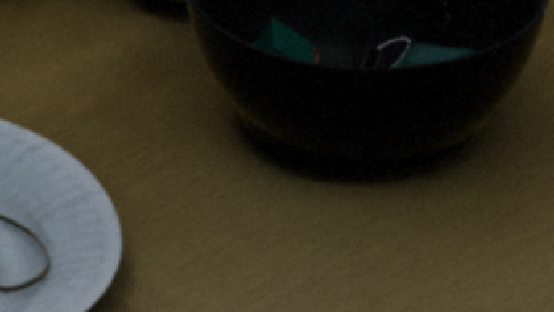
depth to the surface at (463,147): 47 inches
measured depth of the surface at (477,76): 45 inches
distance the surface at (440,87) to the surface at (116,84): 7 inches
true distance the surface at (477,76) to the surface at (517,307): 5 inches
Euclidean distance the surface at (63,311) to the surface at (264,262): 4 inches
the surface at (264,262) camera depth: 44 inches
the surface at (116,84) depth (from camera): 49 inches
